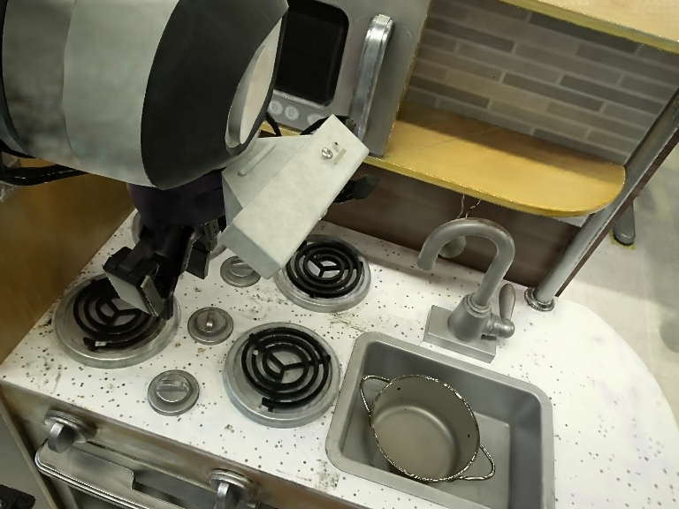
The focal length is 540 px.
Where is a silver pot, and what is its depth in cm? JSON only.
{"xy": [426, 419], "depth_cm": 69.5}
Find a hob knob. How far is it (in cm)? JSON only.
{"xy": [170, 394], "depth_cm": 57.0}
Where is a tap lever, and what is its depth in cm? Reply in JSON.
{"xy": [503, 322], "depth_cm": 67.5}
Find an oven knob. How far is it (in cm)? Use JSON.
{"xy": [62, 436], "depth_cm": 57.4}
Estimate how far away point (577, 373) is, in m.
0.71
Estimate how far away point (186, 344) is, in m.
0.63
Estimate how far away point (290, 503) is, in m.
0.60
